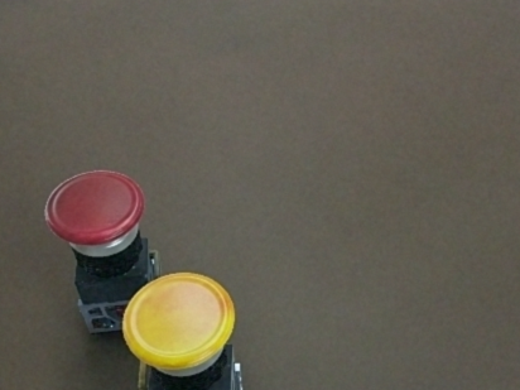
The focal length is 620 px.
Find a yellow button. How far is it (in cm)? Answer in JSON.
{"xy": [197, 375], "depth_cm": 21.9}
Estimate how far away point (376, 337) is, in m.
0.299
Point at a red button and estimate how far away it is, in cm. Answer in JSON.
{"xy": [101, 222], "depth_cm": 24.5}
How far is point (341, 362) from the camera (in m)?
0.290
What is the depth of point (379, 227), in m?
0.347
